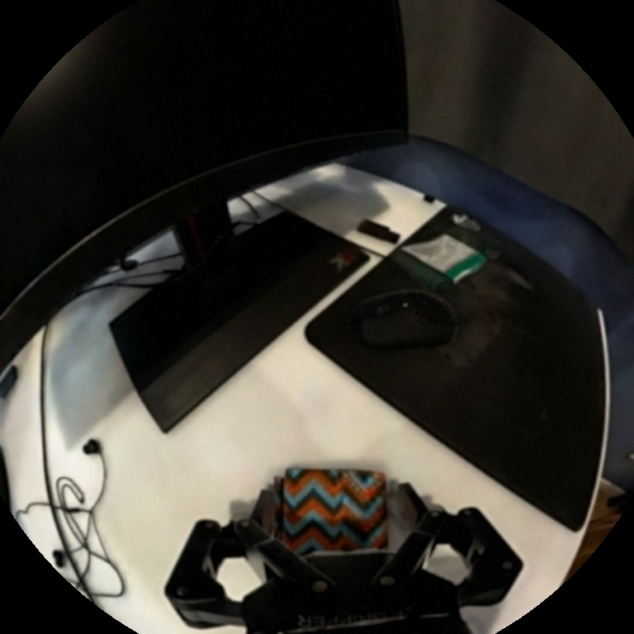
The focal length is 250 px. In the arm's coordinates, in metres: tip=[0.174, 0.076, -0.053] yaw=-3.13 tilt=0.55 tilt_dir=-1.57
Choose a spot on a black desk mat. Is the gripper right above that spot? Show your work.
Black desk mat: at (515, 328)
Where the gripper would land: (335, 491)
Error right in the picture ≈ 0.237 m
Error up in the picture ≈ 0.146 m
Picture right, in the arm's axes = (cos(yaw), sin(yaw)) = (cos(-3.13), sin(-3.13)) = (-1.000, -0.012)
Picture up, in the arm's axes = (-sin(yaw), cos(yaw)) = (0.012, -1.000)
Move = error right × picture right + error up × picture up = 0.237 × (-1.000, -0.012) + 0.146 × (0.012, -1.000) = (-0.235, -0.149) m
Goal = tip + move = (0.174, 0.076) + (-0.235, -0.149) = (-0.061, -0.073) m
Distance to move = √((-0.235)² + (-0.149)²) = 0.278 m
Lined up (within 0.02 m)? 0.278 ≥ 0.02, so no
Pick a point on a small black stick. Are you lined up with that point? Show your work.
Small black stick: at (367, 225)
Where the gripper would land: (335, 491)
Error right in the picture ≈ 0.062 m
Error up in the picture ≈ 0.325 m
Picture right, in the arm's axes = (cos(yaw), sin(yaw)) = (cos(-3.13), sin(-3.13)) = (-1.000, -0.012)
Picture up, in the arm's axes = (-sin(yaw), cos(yaw)) = (0.012, -1.000)
Move = error right × picture right + error up × picture up = 0.062 × (-1.000, -0.012) + 0.325 × (0.012, -1.000) = (-0.058, -0.326) m
Goal = tip + move = (0.174, 0.076) + (-0.058, -0.326) = (0.116, -0.250) m
Distance to move = √((-0.058)² + (-0.326)²) = 0.331 m
Lined up (within 0.02 m)? 0.331 ≥ 0.02, so no
